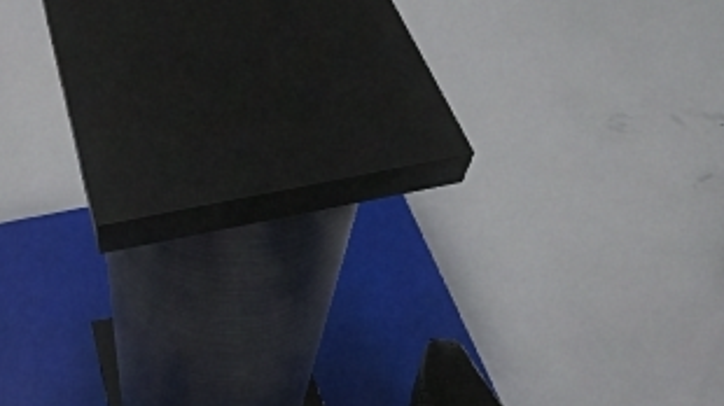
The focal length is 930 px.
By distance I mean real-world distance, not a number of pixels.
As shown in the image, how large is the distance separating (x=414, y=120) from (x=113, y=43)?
0.130 ft

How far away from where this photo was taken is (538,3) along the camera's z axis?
351 millimetres

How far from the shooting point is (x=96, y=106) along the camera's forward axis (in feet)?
0.362

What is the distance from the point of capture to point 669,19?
355mm

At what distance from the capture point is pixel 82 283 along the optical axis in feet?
0.785

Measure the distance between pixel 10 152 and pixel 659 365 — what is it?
0.643 ft

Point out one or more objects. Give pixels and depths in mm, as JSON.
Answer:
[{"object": "dark grey column", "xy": [314, 57], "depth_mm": 121}]

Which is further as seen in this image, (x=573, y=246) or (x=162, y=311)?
(x=573, y=246)

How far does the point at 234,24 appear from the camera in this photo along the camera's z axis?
122mm

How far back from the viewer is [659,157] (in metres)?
0.315

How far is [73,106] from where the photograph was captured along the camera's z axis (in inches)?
4.32

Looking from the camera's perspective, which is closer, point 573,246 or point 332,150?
point 332,150

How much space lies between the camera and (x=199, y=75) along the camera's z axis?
11.6cm

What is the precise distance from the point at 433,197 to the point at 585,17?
0.337 ft

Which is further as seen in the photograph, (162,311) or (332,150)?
(162,311)

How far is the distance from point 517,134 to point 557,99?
0.022 m

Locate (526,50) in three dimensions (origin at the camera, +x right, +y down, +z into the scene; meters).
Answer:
(0.054, -0.052, 0.336)

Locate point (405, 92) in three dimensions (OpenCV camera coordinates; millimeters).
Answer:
(5, -14, 119)
